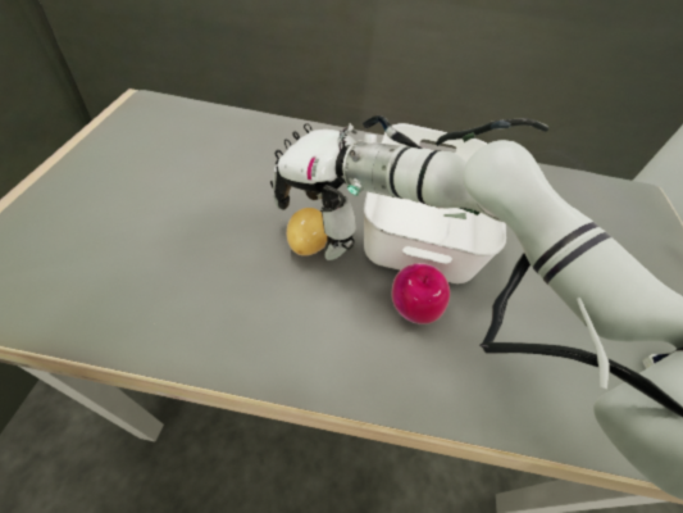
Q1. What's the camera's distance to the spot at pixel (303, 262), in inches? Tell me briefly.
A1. About 21.8 inches from the camera.

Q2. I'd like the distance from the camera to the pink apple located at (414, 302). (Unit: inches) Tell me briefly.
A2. About 17.9 inches.

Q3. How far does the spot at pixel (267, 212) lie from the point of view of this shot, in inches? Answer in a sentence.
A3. I'd say 24.2 inches.

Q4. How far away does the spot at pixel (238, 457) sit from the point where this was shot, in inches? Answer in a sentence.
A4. The spot at pixel (238, 457) sits about 42.2 inches away.

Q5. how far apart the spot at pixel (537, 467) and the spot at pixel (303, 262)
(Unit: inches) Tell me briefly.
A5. Around 15.9 inches, point to point.

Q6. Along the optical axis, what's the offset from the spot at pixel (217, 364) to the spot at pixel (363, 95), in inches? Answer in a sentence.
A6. The spot at pixel (363, 95) is 18.8 inches farther back.

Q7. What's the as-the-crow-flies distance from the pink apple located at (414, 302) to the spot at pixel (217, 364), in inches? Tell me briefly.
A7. Somewhere around 10.2 inches.

